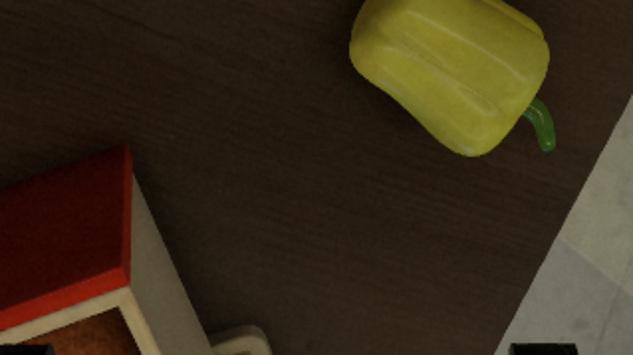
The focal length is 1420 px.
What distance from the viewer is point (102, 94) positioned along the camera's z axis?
46.2 centimetres

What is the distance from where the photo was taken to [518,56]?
42.9cm

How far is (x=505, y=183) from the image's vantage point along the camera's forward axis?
49.7 cm

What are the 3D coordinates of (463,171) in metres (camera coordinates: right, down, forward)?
(0.051, -0.002, 0.493)

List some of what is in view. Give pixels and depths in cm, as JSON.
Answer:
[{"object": "yellow pepper", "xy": [471, 80], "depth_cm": 43.1}]

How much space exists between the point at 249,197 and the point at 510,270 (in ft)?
0.334

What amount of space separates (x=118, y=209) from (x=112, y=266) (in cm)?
3.7

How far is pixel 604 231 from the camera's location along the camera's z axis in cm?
137.3

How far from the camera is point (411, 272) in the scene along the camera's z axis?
509mm

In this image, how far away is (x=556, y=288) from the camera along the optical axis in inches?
55.00

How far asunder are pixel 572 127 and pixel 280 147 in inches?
3.99

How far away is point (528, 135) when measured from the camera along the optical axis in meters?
0.490

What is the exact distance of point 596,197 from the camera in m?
1.354

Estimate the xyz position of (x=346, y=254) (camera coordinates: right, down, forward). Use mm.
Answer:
(11, 27, 502)
